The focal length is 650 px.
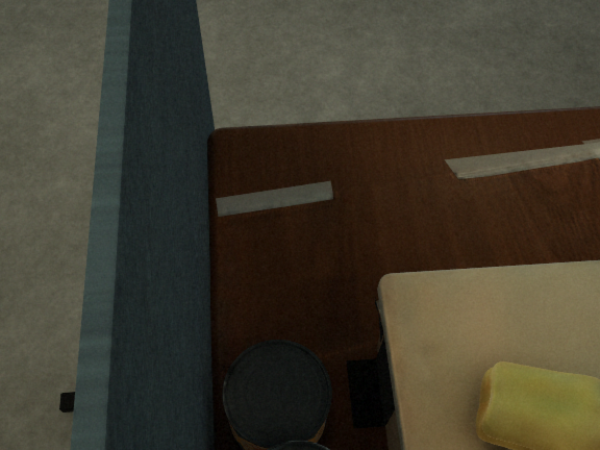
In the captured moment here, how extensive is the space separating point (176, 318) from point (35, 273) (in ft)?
3.331

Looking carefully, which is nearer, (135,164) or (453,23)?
(135,164)

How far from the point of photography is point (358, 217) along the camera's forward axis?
20.08 inches

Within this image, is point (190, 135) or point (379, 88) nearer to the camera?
point (190, 135)

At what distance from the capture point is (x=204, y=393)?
389 mm

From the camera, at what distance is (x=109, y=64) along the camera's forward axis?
0.212 metres

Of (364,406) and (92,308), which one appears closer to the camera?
(92,308)

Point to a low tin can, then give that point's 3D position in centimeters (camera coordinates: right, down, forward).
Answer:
(261, 382), at (-2.3, 9.4, 39.1)

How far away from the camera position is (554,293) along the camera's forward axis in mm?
370

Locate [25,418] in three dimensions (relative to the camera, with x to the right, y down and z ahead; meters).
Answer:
(-0.450, 0.317, 1.073)

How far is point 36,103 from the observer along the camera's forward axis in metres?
1.404

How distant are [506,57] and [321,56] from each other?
0.426 metres

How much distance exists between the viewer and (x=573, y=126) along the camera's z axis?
1.838 feet

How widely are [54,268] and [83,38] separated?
1.933ft

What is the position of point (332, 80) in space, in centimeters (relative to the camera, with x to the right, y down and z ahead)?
(7.3, -32.1, 145.5)

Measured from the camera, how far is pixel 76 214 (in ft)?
4.164

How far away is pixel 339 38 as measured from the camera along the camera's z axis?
1522 millimetres

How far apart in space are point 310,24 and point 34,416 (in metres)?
1.024
